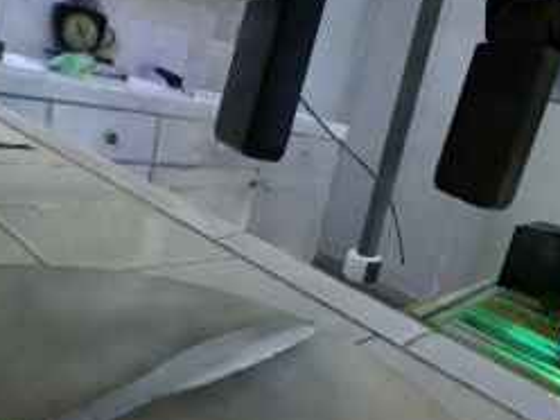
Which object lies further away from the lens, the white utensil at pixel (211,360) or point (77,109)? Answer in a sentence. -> It would be point (77,109).
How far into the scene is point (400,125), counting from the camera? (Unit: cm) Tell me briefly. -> Estimated at 74.1 centimetres.
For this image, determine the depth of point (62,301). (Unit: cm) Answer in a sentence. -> That's 18.9 centimetres.
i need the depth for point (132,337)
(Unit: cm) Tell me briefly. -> Approximately 18.7 centimetres.
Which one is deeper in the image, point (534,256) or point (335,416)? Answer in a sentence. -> The more distant is point (534,256).
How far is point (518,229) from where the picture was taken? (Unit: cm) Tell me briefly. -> 74.8 centimetres or so.
